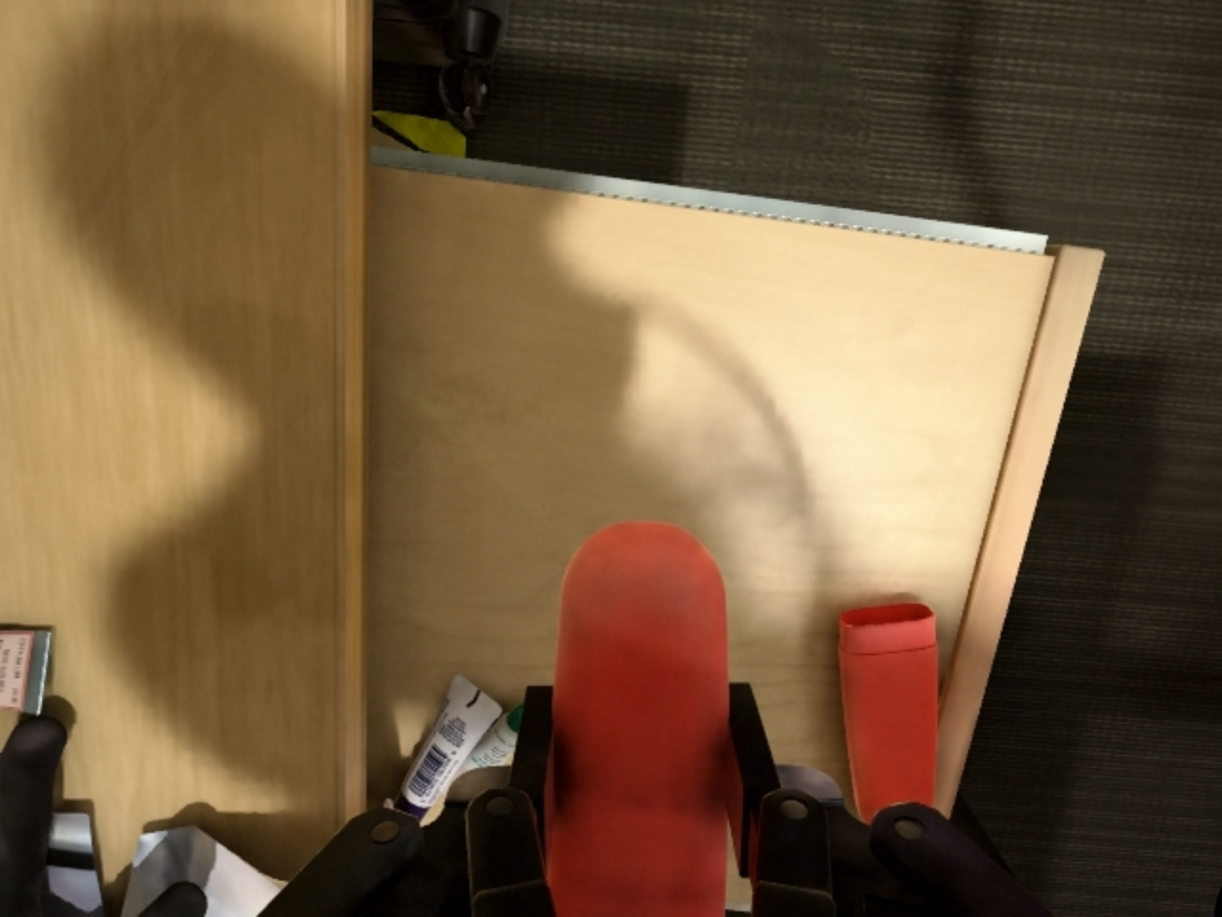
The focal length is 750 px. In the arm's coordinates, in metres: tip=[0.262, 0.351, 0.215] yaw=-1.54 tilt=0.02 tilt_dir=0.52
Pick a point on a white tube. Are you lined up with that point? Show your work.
White tube: at (447, 755)
Spot straight below the gripper: (628, 506)
Error right in the image ~ -0.085 m
Error up in the image ~ -0.117 m
Image right, in the arm's axes = (cos(yaw), sin(yaw)) = (cos(-1.54), sin(-1.54)) = (0.031, -1.000)
Image up, in the arm's axes = (-sin(yaw), cos(yaw)) = (1.000, 0.031)
Move = error right * image right + error up * image up = -0.085 * (0.031, -1.000) + (-0.117) * (1.000, 0.031) = (-0.120, 0.081) m
New position = tip + move = (0.262, 0.351) + (-0.120, 0.081) = (0.142, 0.432) m
Length of the move = sqrt((-0.120)**2 + 0.081**2) = 0.145 m
Lined up (within 0.02 m)? 0.145 >= 0.02, so no
